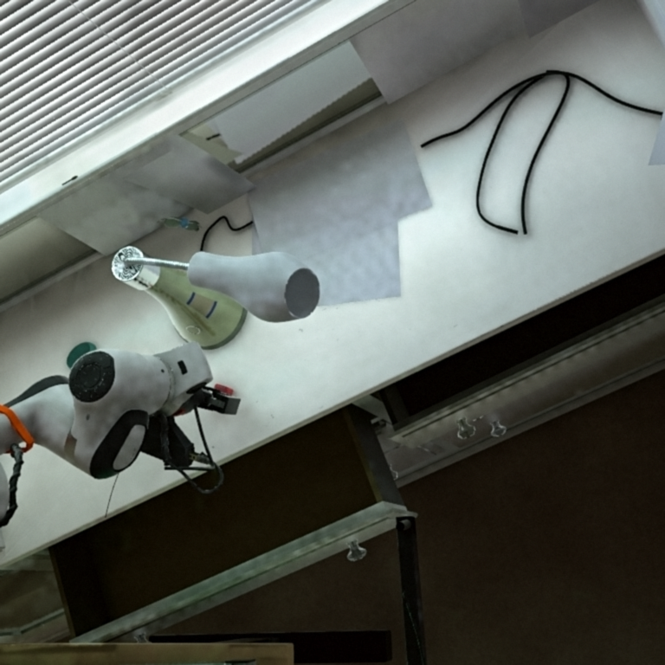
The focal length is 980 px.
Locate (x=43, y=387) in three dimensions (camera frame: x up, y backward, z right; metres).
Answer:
(-0.077, -1.363, -0.402)

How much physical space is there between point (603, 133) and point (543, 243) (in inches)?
7.62

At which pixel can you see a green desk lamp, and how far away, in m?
(209,283), 1.307 m

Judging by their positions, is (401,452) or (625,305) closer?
(625,305)

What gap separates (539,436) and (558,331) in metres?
0.65

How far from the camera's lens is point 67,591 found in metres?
1.79

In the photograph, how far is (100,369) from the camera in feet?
4.21

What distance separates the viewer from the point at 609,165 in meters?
1.49

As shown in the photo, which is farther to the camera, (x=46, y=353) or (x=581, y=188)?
(x=46, y=353)

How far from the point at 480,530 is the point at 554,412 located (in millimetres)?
324

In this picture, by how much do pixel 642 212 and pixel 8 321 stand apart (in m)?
1.13

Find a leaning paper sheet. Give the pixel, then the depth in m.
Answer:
[119, 219], 1.678 m

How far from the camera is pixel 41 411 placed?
4.408ft

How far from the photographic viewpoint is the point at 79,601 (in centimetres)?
180.5

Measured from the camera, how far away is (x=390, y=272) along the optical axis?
1.57 m

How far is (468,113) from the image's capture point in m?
1.59

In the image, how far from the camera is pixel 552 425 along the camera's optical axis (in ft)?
7.49

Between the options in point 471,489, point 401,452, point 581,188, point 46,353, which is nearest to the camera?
point 581,188

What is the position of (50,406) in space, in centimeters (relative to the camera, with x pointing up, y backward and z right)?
(-10.2, -134.4, -38.7)
